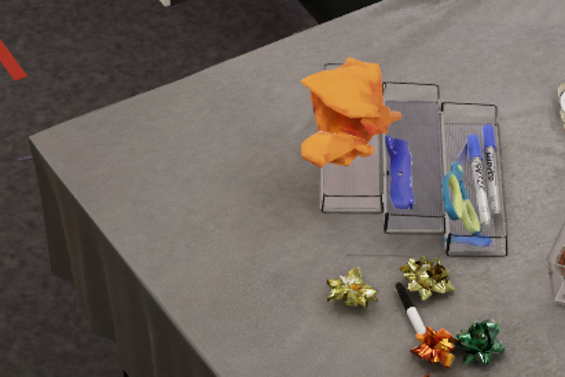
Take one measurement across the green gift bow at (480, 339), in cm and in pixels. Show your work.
Real size ≈ 4.7 cm
Edges: (480, 323), (480, 362)
Apparent size = 362 - 323 = 39 px
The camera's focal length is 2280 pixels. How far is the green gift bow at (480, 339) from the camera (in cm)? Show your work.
Depth = focal length * real size / apparent size = 2280 * 4.7 / 39 = 274.8 cm
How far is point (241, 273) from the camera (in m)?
2.771
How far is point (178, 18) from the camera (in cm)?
432.8
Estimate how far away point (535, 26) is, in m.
3.149
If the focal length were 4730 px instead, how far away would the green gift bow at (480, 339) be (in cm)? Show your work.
Depth = focal length * real size / apparent size = 4730 * 4.7 / 39 = 570.0 cm
